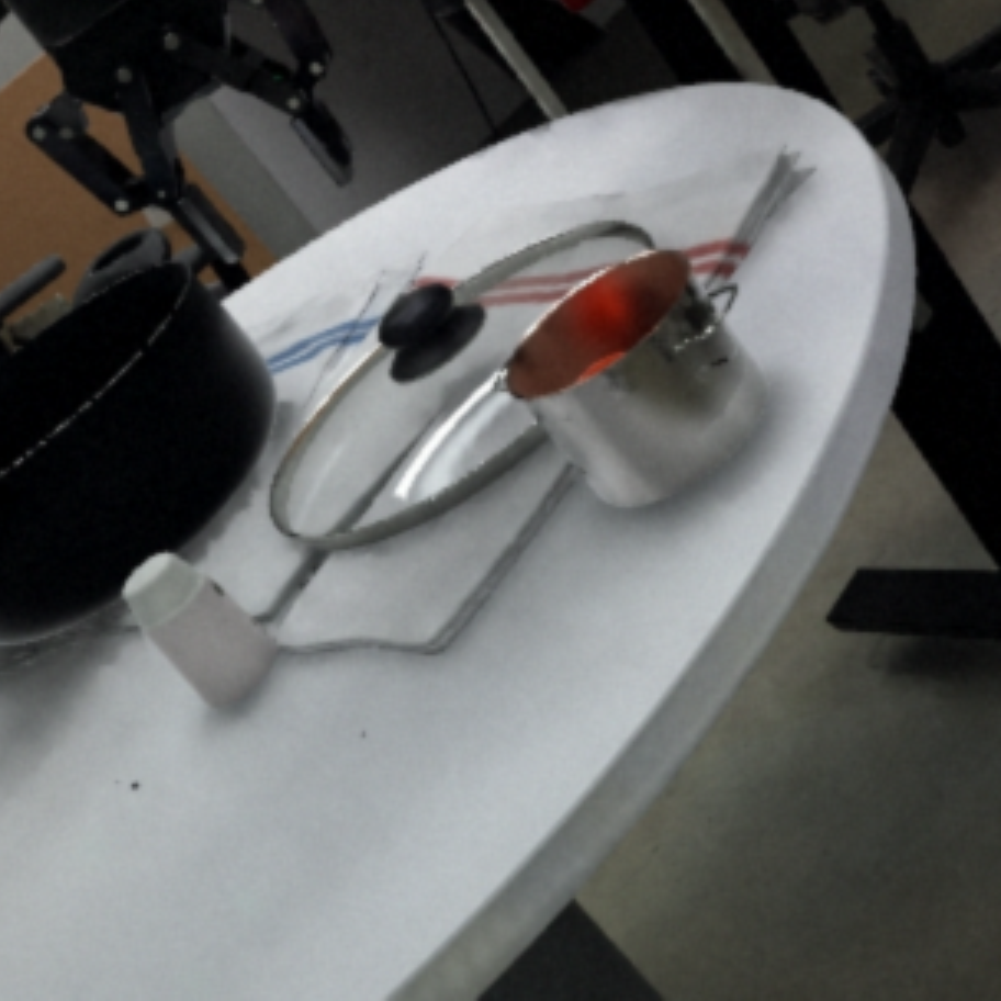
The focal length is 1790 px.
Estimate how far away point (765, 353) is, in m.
0.788
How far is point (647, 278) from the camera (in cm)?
77.9
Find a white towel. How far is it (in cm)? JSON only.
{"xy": [396, 577], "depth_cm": 81.0}
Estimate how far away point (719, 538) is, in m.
0.688
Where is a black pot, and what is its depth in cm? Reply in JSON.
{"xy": [116, 393], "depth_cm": 95.2}
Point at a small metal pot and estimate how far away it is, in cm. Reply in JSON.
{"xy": [676, 370], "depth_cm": 71.3}
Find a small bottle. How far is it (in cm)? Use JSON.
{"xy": [212, 637], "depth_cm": 80.7}
